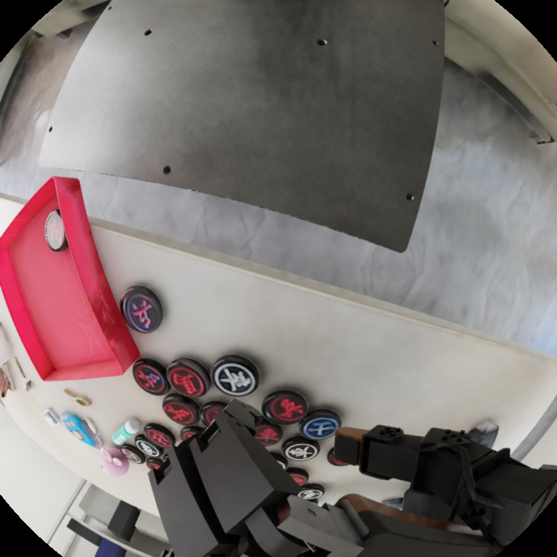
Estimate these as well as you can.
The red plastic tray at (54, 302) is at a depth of 20.0 cm.
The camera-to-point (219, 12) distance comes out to 16.3 cm.
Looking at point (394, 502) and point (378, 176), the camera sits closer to point (378, 176).
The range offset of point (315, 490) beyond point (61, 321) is 4.3 cm.
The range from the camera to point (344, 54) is 17.9 cm.
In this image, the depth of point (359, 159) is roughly 21.2 cm.
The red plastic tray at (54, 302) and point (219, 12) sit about 40.8 cm from each other.
